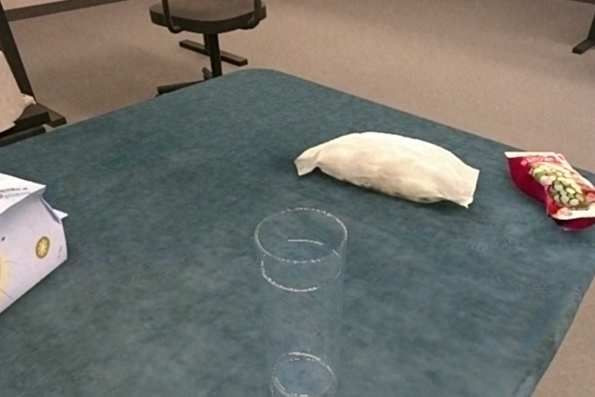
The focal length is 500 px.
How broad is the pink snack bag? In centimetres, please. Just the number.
5.1
